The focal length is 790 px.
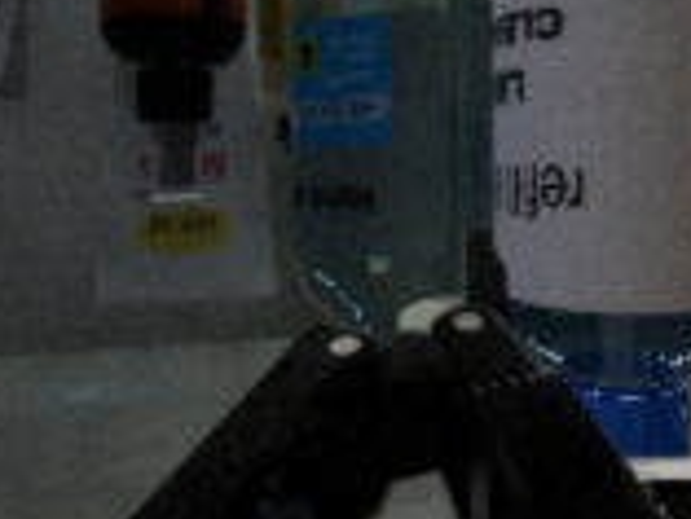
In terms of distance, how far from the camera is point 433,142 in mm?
312

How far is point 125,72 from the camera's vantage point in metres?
0.369

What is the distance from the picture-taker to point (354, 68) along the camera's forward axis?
32.5cm

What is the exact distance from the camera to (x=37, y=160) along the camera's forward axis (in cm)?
53.6

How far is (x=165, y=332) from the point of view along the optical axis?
1.822 ft

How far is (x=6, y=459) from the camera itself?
1.202 feet

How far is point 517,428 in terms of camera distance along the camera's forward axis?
9.3 cm

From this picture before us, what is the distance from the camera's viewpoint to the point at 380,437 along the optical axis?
12.0 cm

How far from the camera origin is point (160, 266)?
15.33 inches
